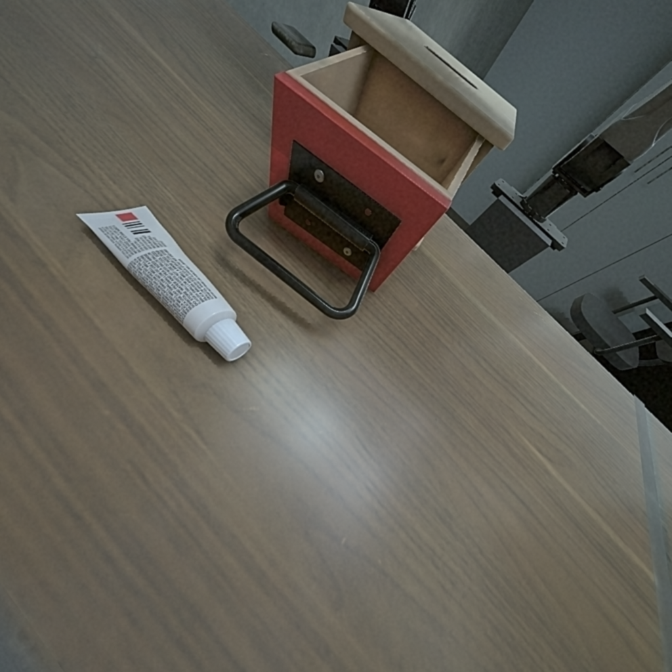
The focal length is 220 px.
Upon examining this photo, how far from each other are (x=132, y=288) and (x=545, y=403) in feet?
1.159

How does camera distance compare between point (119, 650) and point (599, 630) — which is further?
point (599, 630)

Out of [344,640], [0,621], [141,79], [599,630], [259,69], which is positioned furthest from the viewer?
[259,69]

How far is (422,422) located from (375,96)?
0.268m

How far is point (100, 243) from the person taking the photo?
0.438 feet

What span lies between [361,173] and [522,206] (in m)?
0.536

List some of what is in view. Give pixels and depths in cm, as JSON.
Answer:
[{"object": "light wooden box", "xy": [442, 65], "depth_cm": 18.2}, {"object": "white tube", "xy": [140, 228], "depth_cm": 13.4}, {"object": "wooden drawer", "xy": [333, 135], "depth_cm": 12.2}]

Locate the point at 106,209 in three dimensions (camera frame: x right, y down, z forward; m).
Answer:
(-0.148, -0.082, 0.144)

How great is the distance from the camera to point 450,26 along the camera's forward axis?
1218mm

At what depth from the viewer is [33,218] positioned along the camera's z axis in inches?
4.97

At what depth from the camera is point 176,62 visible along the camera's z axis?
24.3 centimetres

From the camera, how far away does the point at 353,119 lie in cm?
12.3

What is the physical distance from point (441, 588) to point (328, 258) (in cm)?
22.7

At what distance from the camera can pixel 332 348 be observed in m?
0.160

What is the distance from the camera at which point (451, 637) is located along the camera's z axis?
0.114 m

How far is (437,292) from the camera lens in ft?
0.774

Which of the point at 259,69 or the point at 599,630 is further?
the point at 259,69

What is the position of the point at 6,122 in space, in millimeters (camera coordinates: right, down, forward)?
(-214, -138, 144)
